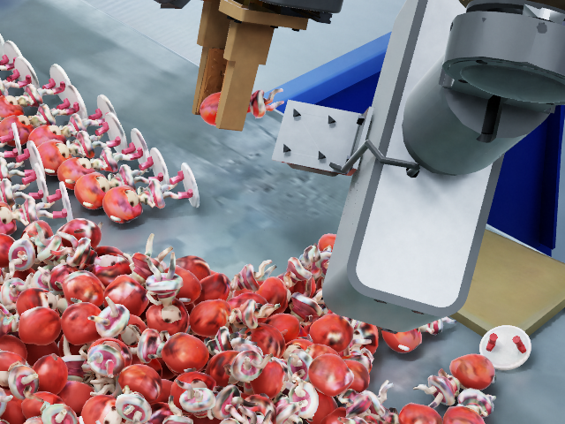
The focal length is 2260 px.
Compute the norm of the vector from the surface at x=462, y=251 to the surface at x=339, y=326. No need to be exact. Answer in a sentence.
My estimate is 22 cm.
Which is further off, the surface at x=462, y=251 or the surface at x=525, y=254? Tell me briefly.
the surface at x=525, y=254
I want to know how far the surface at x=553, y=411 is from the camera. No need to be exact. Answer in a sentence.
I'd say 109 cm.
Could you tell me how far apart the surface at x=525, y=254 and the surface at x=179, y=245 really are? No need to be exact. Tell me briefly.
Roughly 18 cm.
Report the point-to-point distance between the surface at x=99, y=93 and the surface at x=553, y=411. No need to be exact. Tell me briefly.
Around 39 cm, point to point.
Checking: how far is the surface at x=99, y=93 from my camera right now? No need to be exact. Tell me briefly.
Maybe 134 cm.
What depth would a depth sensor at the camera report for the surface at x=398, y=367? No need to be exact. Tell me briefly.
Maybe 112 cm.
